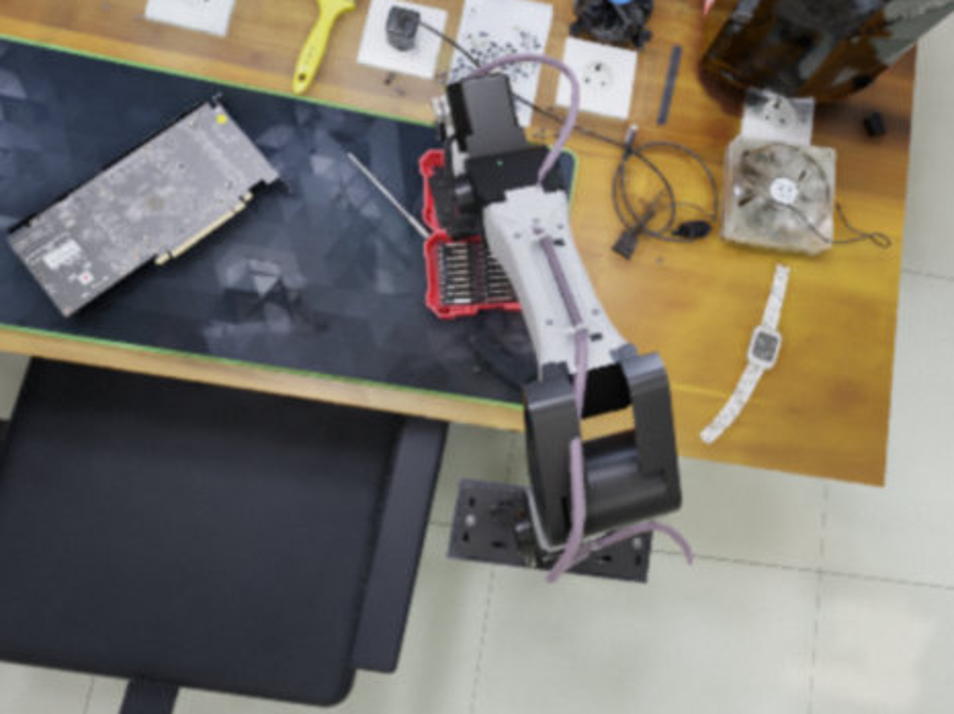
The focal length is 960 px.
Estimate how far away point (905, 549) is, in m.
1.834
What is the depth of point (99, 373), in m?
1.191
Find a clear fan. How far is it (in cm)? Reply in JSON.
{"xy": [785, 230], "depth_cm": 108.8}
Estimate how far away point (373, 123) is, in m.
1.058
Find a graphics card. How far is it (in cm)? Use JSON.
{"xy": [62, 252], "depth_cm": 93.3}
